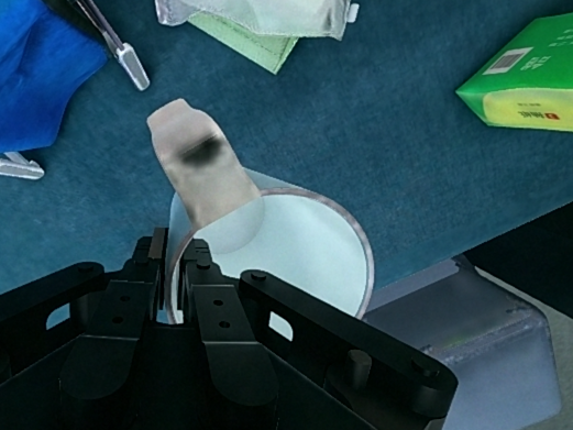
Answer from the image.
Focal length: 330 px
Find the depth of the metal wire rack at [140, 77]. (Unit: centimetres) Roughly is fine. It's 27 centimetres away.
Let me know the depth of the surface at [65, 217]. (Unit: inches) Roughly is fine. Depth: 12 inches.
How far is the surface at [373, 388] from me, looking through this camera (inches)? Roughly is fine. 3 inches.
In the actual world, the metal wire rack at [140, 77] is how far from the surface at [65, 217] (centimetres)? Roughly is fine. Approximately 17 centimetres.
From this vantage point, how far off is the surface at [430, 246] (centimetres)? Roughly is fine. 49 centimetres, roughly.
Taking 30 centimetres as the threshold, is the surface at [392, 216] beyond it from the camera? yes
